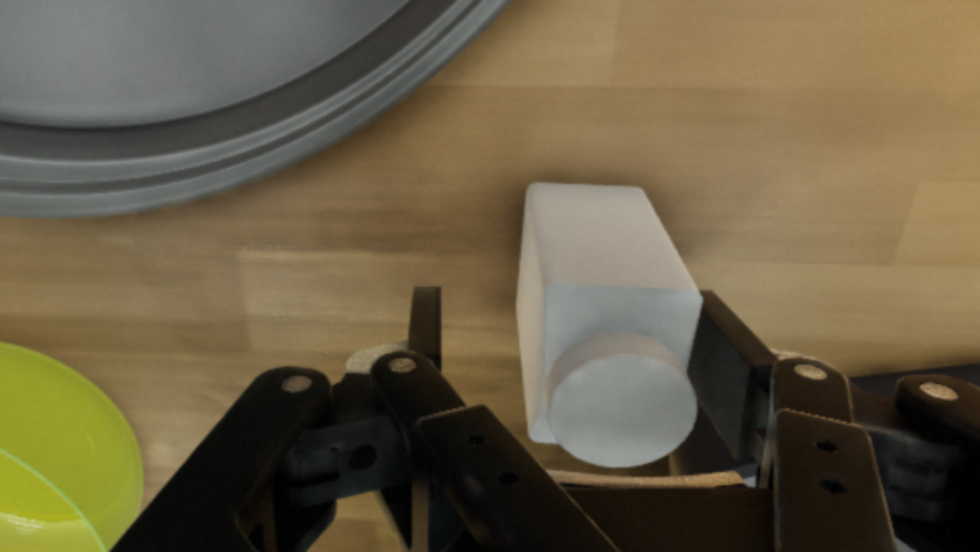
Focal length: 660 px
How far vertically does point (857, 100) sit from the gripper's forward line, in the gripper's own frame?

Up 54 mm.

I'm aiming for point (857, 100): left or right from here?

Right.

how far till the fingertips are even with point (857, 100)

21 mm.

